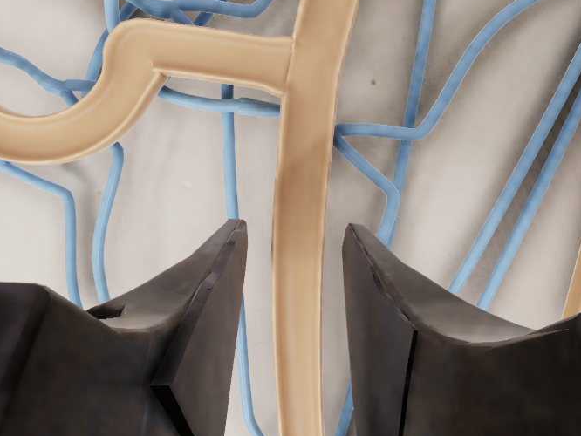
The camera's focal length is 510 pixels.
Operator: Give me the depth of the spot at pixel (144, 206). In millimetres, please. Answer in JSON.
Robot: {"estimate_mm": 195}
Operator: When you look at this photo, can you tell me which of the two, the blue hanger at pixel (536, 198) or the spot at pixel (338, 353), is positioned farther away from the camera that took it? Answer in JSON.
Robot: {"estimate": "spot at pixel (338, 353)"}
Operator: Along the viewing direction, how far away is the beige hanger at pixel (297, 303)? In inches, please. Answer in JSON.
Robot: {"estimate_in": 6.1}
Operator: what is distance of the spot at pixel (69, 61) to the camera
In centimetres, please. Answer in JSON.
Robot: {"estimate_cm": 19.4}
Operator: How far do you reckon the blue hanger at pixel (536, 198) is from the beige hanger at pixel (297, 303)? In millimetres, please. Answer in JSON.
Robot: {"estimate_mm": 83}
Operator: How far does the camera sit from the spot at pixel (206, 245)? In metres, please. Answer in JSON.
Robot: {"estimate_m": 0.117}
